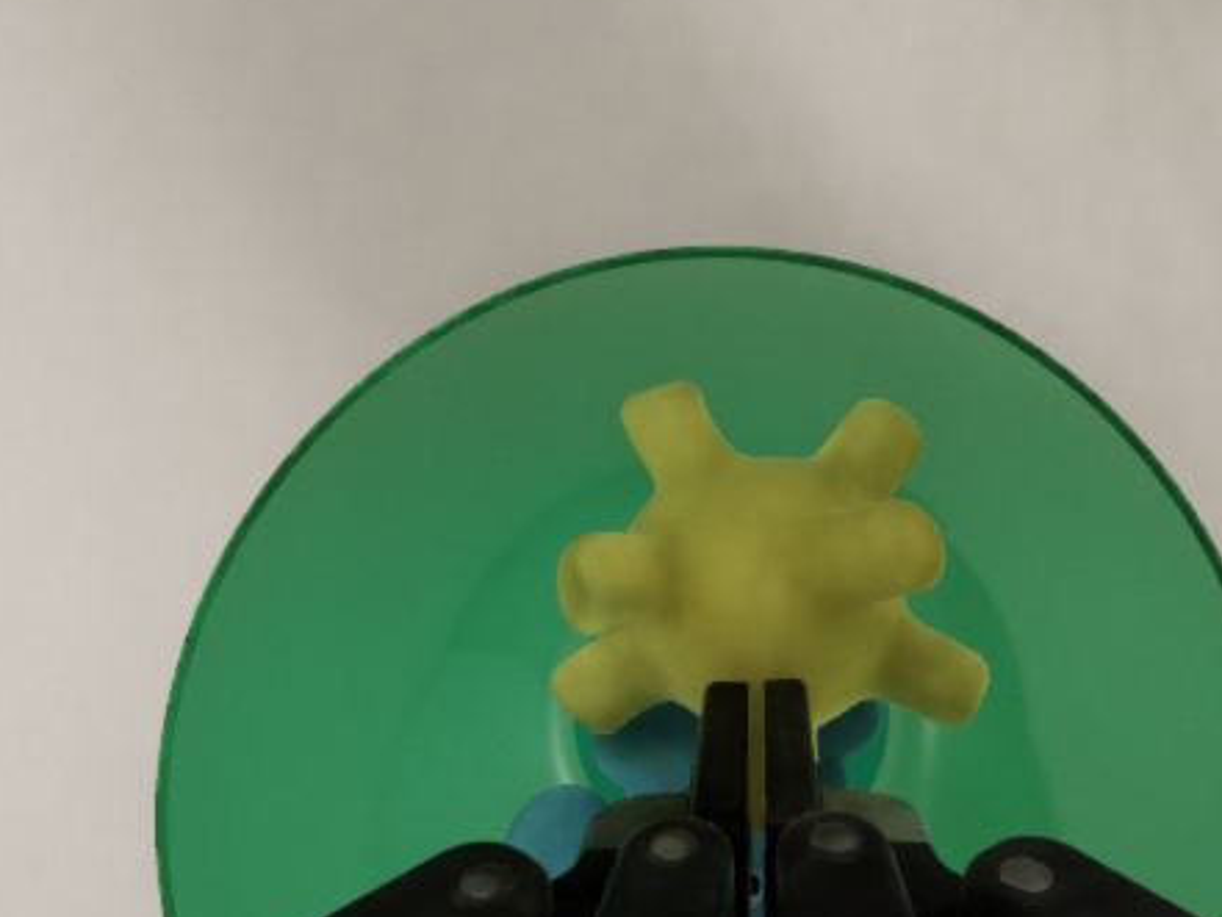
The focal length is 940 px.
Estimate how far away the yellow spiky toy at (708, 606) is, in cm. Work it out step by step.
True span ≈ 5.9 cm
Opposite edges: (560, 593), (922, 625)
Apparent span = √((922 - 560)² + (625 - 593)²) = 363 px
Depth = focal length × true span / apparent span = 940 × 5.9 / 363 = 15.3 cm
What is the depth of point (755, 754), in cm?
13.1
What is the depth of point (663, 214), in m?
0.22
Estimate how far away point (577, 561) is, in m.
0.13
